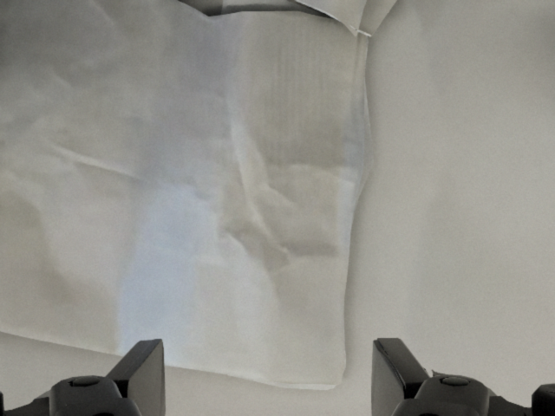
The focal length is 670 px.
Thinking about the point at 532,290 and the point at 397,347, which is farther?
the point at 532,290

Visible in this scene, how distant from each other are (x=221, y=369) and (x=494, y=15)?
7.55 inches

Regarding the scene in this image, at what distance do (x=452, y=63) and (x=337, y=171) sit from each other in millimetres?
67

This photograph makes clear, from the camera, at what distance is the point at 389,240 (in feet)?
0.952

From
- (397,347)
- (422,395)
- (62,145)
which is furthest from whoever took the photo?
(62,145)

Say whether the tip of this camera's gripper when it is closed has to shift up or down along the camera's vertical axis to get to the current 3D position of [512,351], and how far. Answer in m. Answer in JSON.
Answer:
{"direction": "down", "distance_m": 0.021}

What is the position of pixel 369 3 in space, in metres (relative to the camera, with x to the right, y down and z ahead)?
(0.038, -0.085, 0.277)

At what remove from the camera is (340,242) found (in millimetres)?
286

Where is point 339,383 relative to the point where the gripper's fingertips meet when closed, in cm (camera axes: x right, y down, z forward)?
(2.9, 3.5, 12.5)

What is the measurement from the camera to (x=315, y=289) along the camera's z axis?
287 millimetres

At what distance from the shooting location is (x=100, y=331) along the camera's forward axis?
291 mm

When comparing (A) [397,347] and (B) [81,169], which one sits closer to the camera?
(A) [397,347]

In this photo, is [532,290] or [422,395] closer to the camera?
[422,395]

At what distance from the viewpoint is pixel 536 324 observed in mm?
292

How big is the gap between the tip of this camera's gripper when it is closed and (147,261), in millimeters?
133

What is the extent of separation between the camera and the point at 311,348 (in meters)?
0.289

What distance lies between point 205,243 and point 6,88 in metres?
0.107

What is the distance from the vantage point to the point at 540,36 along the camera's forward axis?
0.928 feet

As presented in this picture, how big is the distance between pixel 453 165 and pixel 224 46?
110mm

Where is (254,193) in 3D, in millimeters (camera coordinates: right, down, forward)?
(-10, -6, 282)

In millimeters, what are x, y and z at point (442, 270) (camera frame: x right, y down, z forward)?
(72, 27, 291)

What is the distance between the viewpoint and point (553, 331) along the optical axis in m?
0.292

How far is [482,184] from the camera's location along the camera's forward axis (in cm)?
28.8

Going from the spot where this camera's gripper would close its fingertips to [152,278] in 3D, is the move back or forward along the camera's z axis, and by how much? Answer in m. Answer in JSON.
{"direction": "forward", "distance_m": 0.120}

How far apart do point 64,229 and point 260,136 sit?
9.4 centimetres

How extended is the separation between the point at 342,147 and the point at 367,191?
22 mm

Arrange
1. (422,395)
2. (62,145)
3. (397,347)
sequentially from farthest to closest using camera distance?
(62,145) > (397,347) > (422,395)
